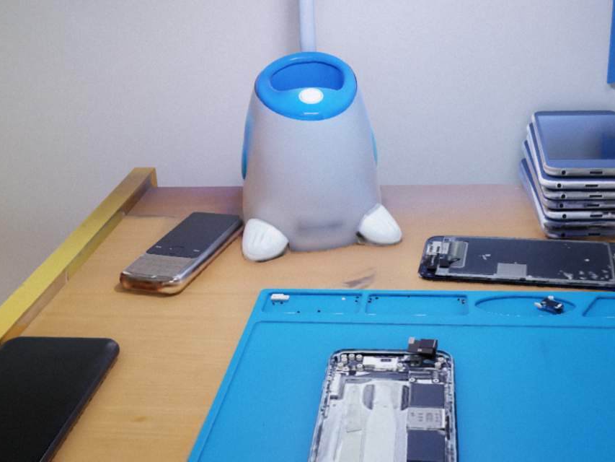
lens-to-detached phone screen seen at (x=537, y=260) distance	54 centimeters
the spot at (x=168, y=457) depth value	39 centimeters
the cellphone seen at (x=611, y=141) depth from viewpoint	59 centimeters
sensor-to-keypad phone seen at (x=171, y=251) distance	57 centimeters
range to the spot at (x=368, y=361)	44 centimeters
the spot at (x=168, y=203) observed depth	69 centimeters
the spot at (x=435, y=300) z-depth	51 centimeters
